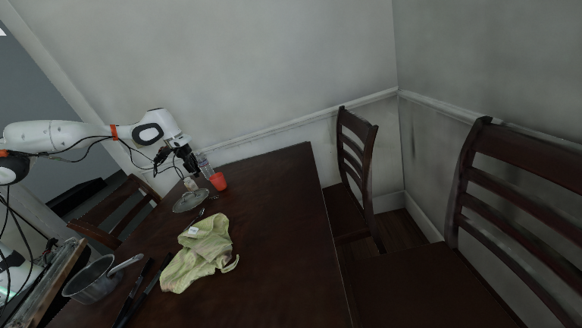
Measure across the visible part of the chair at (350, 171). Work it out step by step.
Physical size ≈ 66.3 cm
Edges: (347, 110), (355, 240)
Apparent size = √((355 - 347)² + (240 - 110)²) = 130 px
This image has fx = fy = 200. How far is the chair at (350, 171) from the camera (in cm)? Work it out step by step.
Depth = focal length × physical size / apparent size = 200 × 66.3 / 130 = 102.0 cm
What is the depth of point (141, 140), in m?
0.829
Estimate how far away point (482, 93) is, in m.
0.628
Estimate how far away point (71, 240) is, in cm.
105.9
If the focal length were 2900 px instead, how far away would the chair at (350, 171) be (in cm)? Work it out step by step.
Depth = focal length × physical size / apparent size = 2900 × 66.3 / 130 = 1479.0 cm
